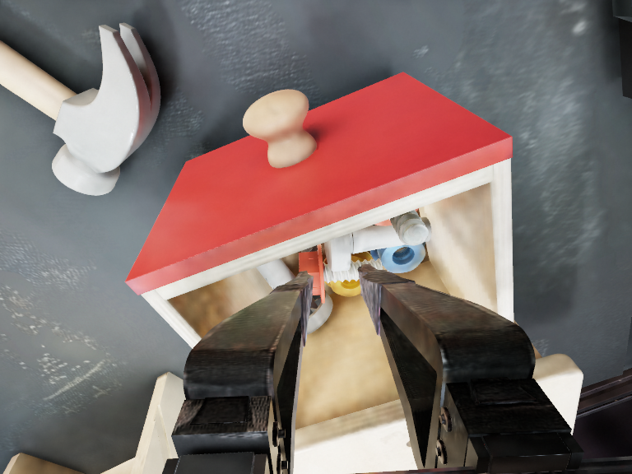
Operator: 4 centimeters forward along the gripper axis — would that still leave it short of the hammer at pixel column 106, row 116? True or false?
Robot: false
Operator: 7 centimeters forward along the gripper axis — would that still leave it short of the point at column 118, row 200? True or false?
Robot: false
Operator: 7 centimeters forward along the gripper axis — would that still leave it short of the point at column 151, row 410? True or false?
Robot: false
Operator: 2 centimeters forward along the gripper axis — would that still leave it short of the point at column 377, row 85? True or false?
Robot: true
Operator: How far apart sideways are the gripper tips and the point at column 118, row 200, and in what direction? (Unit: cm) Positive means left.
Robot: 11.9
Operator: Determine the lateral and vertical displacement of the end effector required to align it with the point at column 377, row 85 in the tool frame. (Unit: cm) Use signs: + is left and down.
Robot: [-1.9, -7.4]
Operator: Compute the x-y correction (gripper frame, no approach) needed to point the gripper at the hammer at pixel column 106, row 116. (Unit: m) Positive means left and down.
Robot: [0.094, -0.065]
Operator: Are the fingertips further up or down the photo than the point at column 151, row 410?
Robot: up
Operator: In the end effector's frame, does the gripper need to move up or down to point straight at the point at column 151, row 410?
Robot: down
